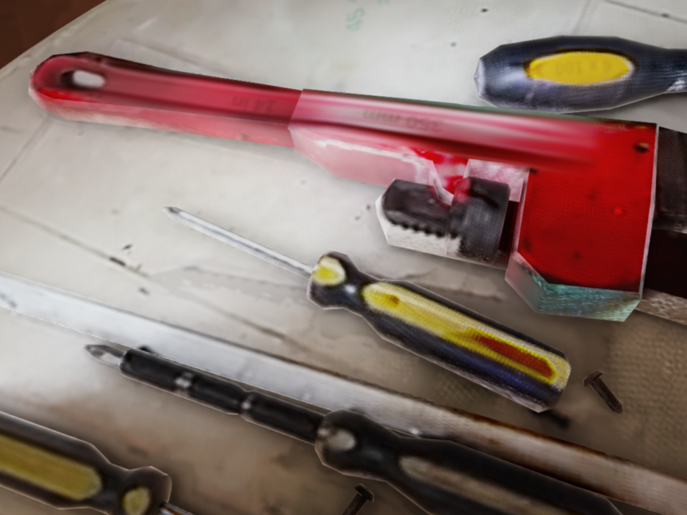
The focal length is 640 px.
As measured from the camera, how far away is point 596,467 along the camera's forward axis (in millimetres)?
195

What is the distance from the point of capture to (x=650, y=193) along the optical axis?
0.669ft

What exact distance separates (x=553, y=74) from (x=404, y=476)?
0.15 meters

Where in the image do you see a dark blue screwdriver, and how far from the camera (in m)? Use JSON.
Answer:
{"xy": [614, 72], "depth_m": 0.225}

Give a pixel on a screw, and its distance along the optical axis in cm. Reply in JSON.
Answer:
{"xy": [595, 376], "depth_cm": 20.0}

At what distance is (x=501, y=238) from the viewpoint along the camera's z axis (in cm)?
21.0

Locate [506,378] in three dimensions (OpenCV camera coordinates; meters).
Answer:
(0.049, 0.037, 0.193)

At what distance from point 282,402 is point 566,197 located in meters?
0.11

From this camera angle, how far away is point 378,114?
9.08 inches

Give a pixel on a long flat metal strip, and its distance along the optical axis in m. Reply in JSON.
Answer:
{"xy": [379, 407], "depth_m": 0.209}

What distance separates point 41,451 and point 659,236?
0.20m

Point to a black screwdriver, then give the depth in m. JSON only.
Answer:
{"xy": [499, 494], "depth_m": 0.176}

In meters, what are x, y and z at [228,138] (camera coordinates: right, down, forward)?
(-0.045, -0.047, 0.256)

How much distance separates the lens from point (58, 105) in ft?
0.86

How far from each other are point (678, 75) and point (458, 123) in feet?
0.27

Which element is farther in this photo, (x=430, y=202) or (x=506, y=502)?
(x=430, y=202)

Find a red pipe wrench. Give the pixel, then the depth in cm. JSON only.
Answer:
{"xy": [538, 175], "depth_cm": 21.1}

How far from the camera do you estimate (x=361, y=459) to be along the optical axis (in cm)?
18.9

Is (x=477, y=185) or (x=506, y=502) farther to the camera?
(x=477, y=185)

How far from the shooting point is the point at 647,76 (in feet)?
0.75

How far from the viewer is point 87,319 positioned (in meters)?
0.23

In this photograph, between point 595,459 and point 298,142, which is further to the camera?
point 298,142
